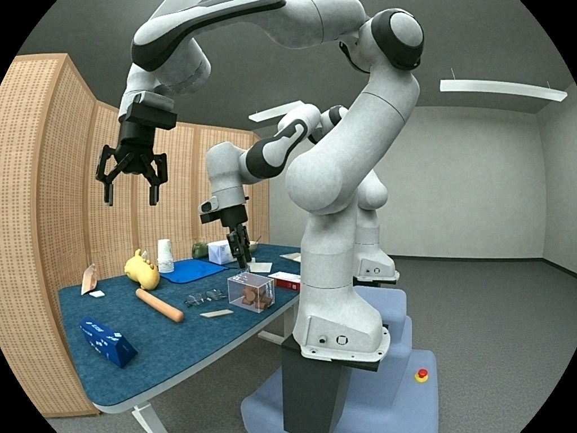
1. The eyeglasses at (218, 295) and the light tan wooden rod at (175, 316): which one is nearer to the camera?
The light tan wooden rod.
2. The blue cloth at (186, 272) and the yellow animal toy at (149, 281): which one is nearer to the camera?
The yellow animal toy.
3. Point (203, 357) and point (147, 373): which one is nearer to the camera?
Point (147, 373).
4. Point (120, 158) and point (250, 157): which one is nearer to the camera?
Point (120, 158).
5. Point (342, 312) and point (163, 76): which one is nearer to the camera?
Point (163, 76).
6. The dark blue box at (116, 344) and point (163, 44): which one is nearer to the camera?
Point (163, 44).
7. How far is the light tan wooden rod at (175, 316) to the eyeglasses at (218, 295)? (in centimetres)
19.7 centimetres.
